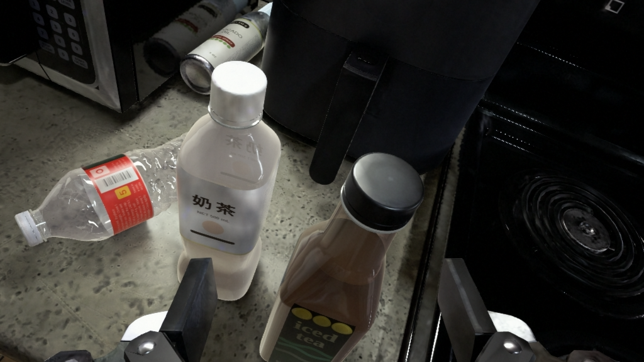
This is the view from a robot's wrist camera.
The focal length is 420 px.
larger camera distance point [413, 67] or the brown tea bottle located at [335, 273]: Point [413, 67]
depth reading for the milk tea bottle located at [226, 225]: 281 millimeters
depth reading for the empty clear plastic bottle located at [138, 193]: 354 millimeters
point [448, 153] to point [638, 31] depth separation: 146 millimeters
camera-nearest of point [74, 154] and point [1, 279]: Point [1, 279]
